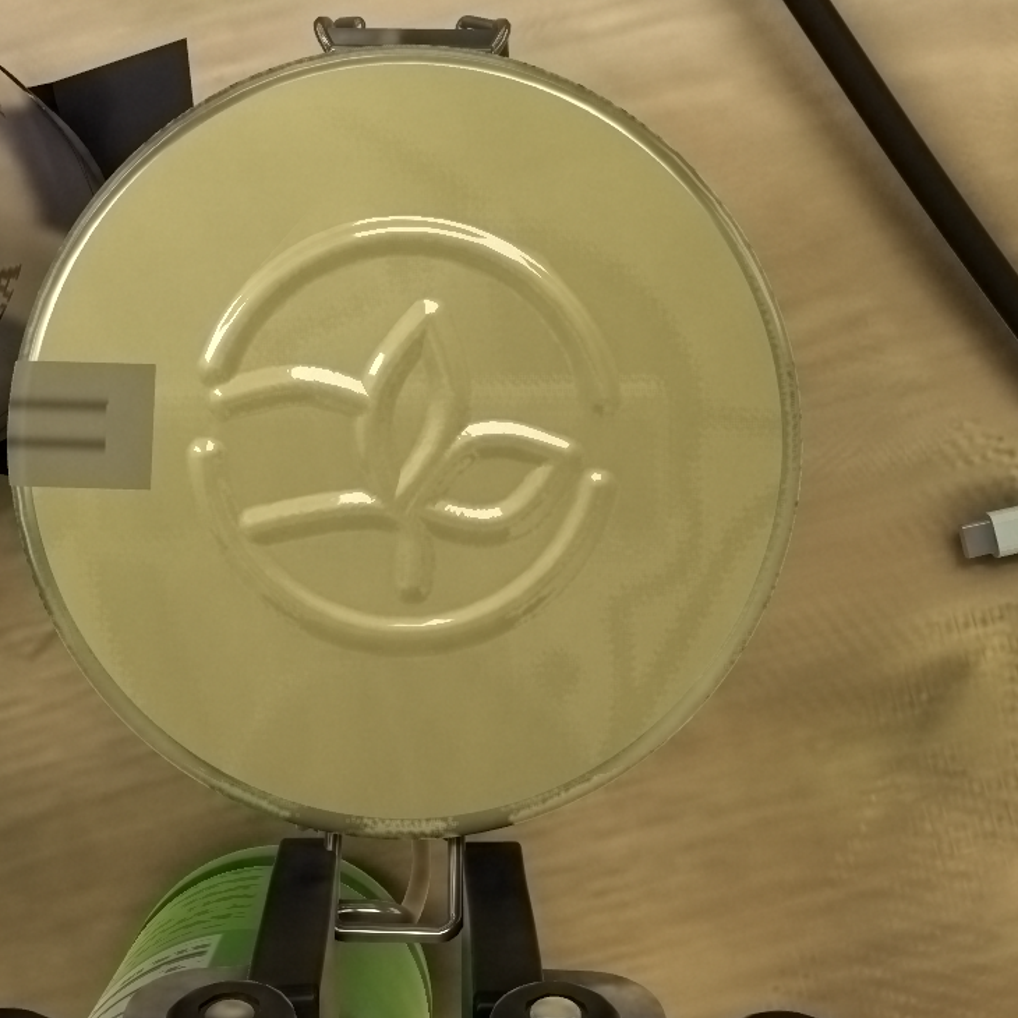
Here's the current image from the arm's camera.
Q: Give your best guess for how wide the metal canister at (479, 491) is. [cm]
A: 9 cm
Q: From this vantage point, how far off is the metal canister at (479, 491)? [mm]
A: 169 mm
